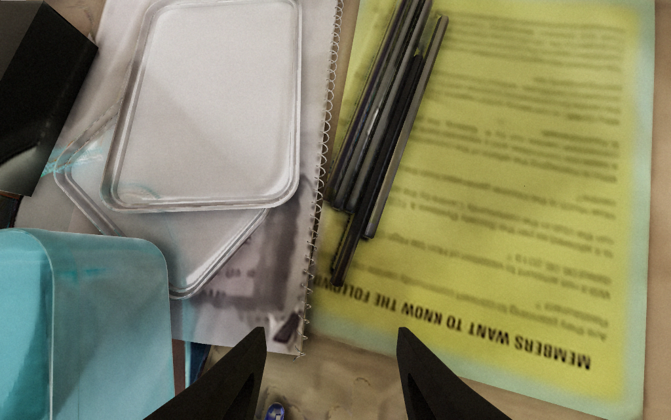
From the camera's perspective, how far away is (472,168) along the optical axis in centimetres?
15.8

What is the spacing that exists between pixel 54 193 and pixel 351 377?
0.788ft

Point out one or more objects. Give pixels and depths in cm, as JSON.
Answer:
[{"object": "white plastic tray", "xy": [195, 131], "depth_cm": 16.5}, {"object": "spiral notebook", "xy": [240, 287], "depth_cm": 14.6}, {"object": "dark pencil", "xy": [339, 281], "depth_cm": 14.3}]

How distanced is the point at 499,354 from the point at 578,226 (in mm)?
91

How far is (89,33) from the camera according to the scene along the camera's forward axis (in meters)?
0.207

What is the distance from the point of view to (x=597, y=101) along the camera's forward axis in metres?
0.161

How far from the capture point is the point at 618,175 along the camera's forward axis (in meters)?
0.150

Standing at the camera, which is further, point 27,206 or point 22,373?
point 27,206

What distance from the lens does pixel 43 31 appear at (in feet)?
0.552

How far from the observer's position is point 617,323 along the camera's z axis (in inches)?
5.24

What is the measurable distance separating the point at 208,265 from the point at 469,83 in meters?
0.217

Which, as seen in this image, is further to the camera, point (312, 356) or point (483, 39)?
point (483, 39)

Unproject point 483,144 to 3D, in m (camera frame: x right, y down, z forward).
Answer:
(0.100, -0.044, 0.161)

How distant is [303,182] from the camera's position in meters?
0.159

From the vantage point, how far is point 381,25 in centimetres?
18.8

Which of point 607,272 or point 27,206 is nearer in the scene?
point 607,272

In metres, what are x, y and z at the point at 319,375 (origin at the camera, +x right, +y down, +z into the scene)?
(-0.010, 0.098, 0.142)

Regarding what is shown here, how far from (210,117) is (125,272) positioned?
4.30 inches
